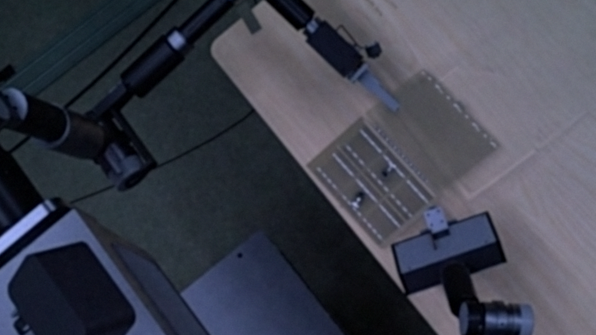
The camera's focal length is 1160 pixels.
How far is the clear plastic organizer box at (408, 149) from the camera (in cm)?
183.1
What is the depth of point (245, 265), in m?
2.148
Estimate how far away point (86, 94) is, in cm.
272.4
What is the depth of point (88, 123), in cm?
173.8
